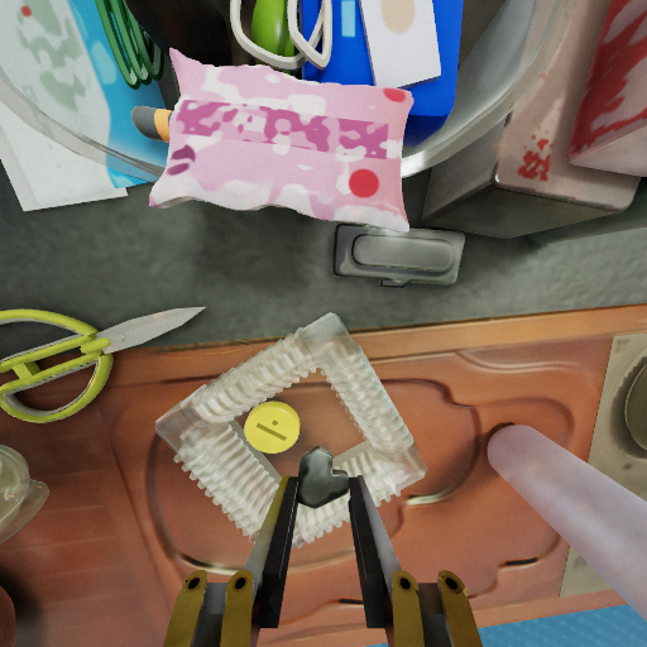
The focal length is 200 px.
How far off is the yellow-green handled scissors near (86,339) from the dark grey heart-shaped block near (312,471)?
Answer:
The distance is about 21 centimeters.
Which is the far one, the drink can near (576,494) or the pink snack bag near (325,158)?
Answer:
The drink can is the farther one.
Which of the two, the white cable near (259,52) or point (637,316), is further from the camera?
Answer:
Point (637,316) is the farther one.
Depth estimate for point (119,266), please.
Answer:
Maybe 16 centimeters.
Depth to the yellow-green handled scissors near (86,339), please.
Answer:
16 centimeters, roughly.
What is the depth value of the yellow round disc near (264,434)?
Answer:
Looks like 17 centimeters.
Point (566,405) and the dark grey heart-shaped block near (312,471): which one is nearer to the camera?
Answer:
The dark grey heart-shaped block near (312,471) sits closer.
